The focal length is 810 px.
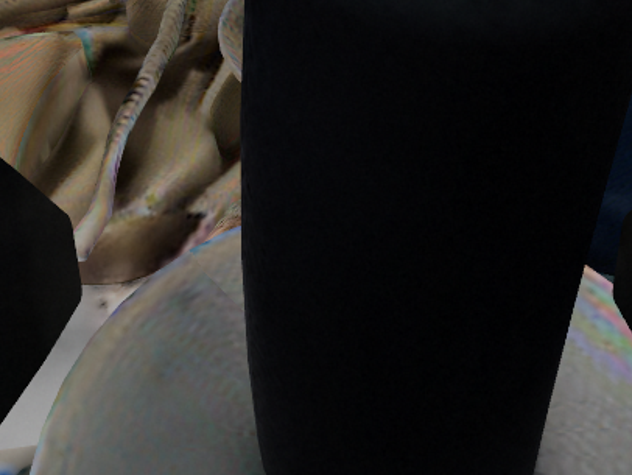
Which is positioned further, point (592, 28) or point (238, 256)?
point (238, 256)

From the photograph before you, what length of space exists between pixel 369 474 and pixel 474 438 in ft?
0.05

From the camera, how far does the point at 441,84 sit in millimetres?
64

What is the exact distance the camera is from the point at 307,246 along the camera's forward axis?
0.08m

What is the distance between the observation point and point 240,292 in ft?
0.58

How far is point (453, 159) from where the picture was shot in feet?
0.23

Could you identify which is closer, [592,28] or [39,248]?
[592,28]

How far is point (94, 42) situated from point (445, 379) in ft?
1.84

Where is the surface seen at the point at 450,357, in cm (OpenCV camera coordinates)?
(1.4, 1.2, 8.4)

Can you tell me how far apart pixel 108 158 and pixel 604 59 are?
12.89 inches

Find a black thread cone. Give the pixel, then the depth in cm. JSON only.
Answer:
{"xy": [410, 111], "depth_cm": 6.6}

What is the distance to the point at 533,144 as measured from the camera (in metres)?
0.07

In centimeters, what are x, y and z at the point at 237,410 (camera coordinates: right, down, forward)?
(-1.5, 3.2, 15.4)

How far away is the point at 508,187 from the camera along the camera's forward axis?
7.1 centimetres

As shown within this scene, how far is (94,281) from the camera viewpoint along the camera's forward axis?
0.46m

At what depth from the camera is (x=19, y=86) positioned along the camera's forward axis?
1.727ft

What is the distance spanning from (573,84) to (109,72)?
54.9 cm
